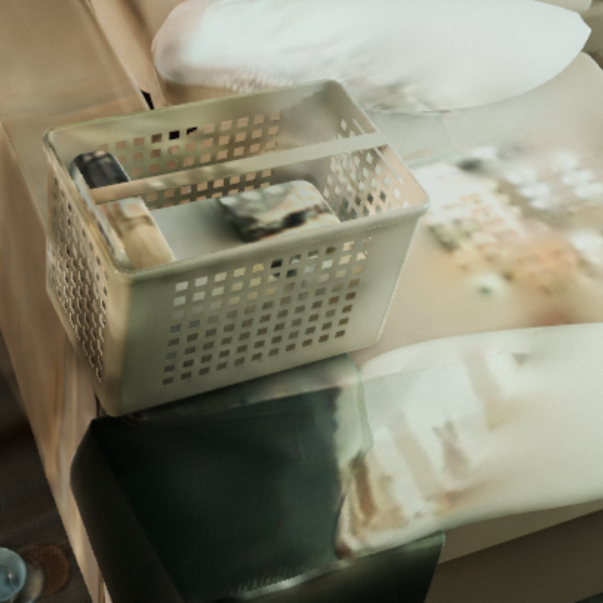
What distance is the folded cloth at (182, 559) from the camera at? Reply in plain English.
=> Along the camera's viewing axis, the folded cloth at (182, 559) is 161 centimetres out.
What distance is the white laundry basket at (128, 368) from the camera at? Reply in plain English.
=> Along the camera's viewing axis, the white laundry basket at (128, 368) is 166 centimetres out.
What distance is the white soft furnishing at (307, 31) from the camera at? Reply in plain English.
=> Along the camera's viewing axis, the white soft furnishing at (307, 31) is 216 centimetres out.
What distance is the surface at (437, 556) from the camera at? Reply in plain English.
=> Along the camera's viewing axis, the surface at (437, 556) is 171 centimetres out.
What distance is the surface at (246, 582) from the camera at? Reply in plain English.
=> Along the camera's viewing axis, the surface at (246, 582) is 161 centimetres out.
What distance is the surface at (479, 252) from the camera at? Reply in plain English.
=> Along the camera's viewing axis, the surface at (479, 252) is 206 centimetres out.
